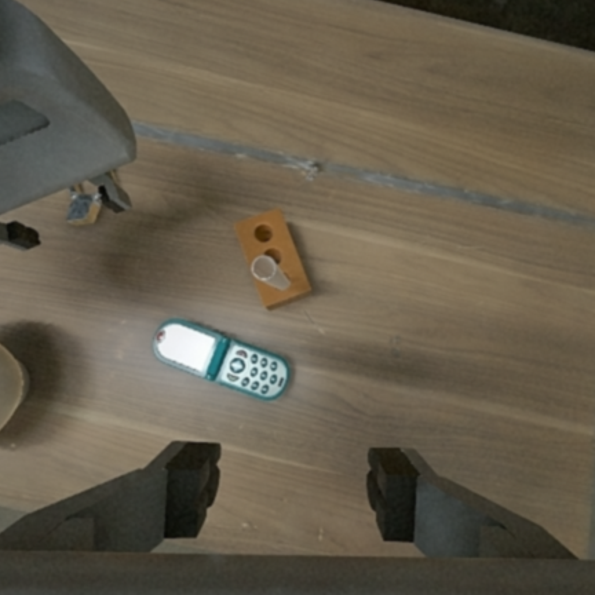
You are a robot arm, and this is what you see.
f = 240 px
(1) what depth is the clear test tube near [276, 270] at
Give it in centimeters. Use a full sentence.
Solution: The distance from the camera to the clear test tube near [276, 270] is 15.1 cm.
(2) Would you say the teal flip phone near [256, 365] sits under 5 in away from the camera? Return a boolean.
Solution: false
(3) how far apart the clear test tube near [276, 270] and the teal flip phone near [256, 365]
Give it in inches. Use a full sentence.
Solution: The clear test tube near [276, 270] and the teal flip phone near [256, 365] are 6.1 in apart.
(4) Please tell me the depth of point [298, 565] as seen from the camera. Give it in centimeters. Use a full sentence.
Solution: The z-distance from the camera to point [298, 565] is 2.9 cm.
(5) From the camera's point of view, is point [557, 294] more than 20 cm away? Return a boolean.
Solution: true
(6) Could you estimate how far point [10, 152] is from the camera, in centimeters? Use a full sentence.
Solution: Seen from the camera, point [10, 152] lies at a depth of 16.5 cm.
